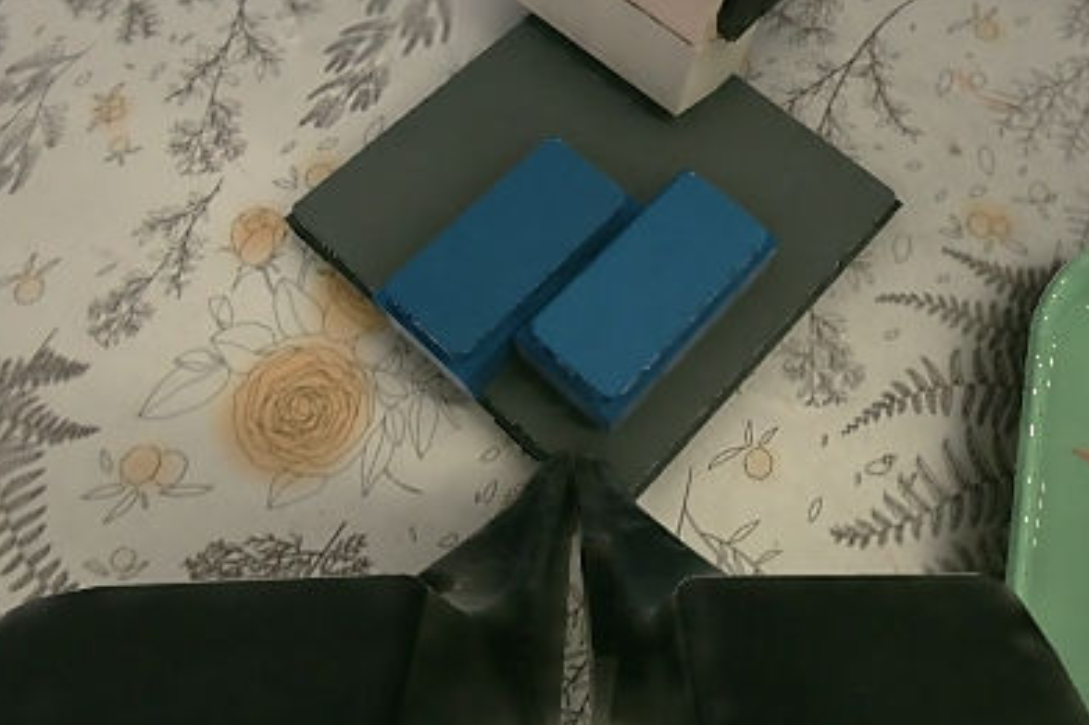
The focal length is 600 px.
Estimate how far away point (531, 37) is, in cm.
18.5
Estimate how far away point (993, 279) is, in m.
0.182
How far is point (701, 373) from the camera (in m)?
0.156
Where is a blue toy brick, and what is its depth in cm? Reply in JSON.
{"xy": [465, 315], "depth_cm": 13.9}
